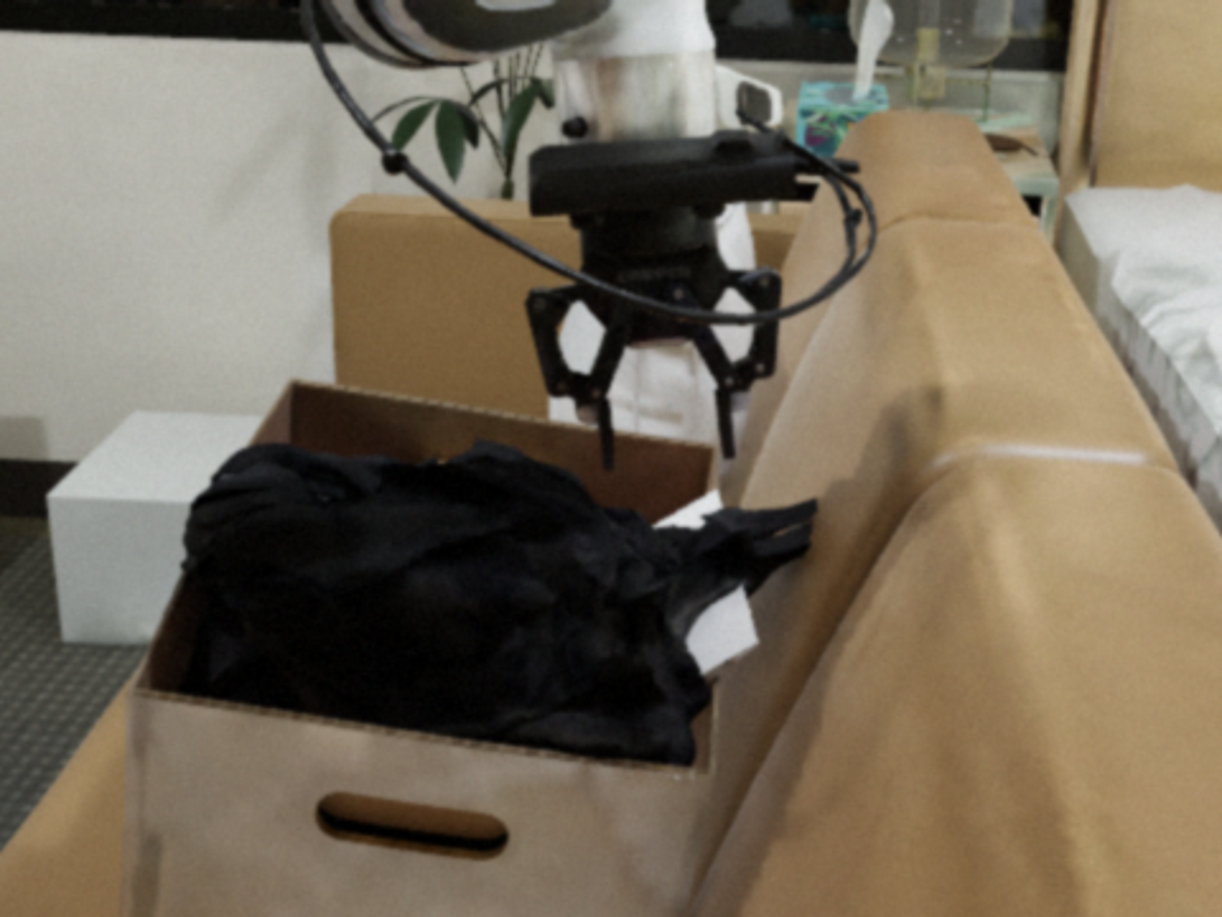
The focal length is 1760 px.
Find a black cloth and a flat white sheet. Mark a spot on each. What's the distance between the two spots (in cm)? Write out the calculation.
Black cloth: pixel (451, 566), depth ≈ 99.2 cm
Flat white sheet: pixel (719, 643), depth ≈ 104.6 cm
Offset in the image plane ≈ 15.7 cm
Depth offset = 104.6 - 99.2 = 5.4 cm
Total distance = √(offset in the image plane² + depth offset²) = √(15.7² + 5.4²) = 16.6 cm
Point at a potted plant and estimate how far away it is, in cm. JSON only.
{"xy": [456, 120], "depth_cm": 248.7}
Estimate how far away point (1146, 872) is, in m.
0.56
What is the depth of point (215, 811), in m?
0.96
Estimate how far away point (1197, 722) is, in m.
0.66
